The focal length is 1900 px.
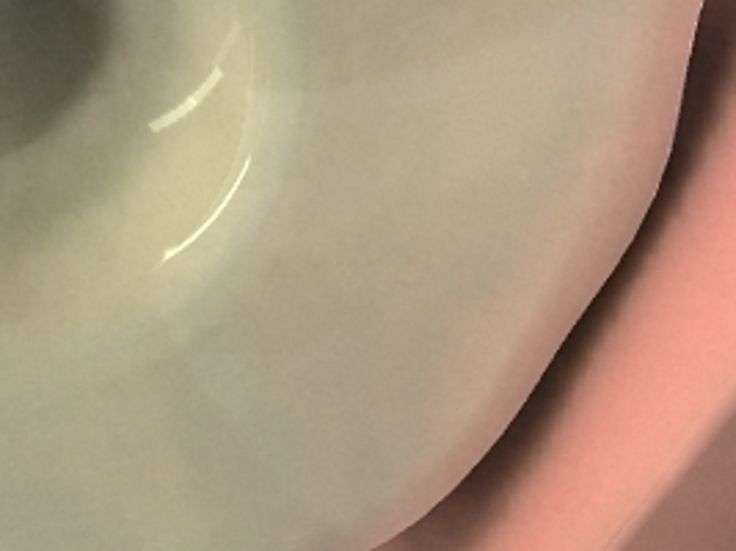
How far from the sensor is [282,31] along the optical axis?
14.4 centimetres

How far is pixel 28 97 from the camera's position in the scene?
0.531ft

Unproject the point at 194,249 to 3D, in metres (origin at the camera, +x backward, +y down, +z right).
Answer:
(-0.150, -0.002, -0.014)

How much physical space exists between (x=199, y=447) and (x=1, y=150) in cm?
3.0

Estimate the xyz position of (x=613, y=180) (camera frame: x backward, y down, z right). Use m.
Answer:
(-0.154, -0.008, 0.020)

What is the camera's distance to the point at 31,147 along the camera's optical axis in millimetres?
157

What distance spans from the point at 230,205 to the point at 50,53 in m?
0.028

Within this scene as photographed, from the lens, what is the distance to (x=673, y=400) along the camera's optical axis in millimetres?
150

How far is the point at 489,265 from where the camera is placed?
15.6 cm

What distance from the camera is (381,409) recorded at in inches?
6.29

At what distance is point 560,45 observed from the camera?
0.149m

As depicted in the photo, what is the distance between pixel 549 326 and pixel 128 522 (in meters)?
0.039

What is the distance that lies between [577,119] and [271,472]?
39mm

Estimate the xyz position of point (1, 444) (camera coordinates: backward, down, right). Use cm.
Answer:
(-15.5, 1.4, -3.0)

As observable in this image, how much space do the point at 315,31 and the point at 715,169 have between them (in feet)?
0.115

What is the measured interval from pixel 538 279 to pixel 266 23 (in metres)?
0.032

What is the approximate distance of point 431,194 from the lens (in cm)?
15.2

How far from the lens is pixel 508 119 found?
0.494 ft
